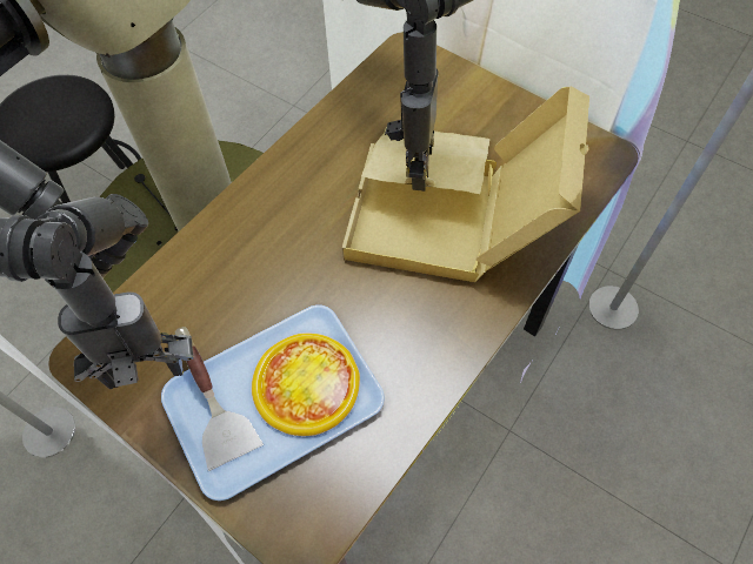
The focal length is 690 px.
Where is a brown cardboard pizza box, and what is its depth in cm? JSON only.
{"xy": [554, 187], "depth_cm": 107.2}
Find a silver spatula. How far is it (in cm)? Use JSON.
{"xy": [217, 443], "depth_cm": 107.5}
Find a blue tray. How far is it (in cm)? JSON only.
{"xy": [231, 393], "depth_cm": 111.8}
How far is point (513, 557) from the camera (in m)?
1.674
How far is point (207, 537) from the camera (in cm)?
171.8
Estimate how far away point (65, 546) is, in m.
1.718
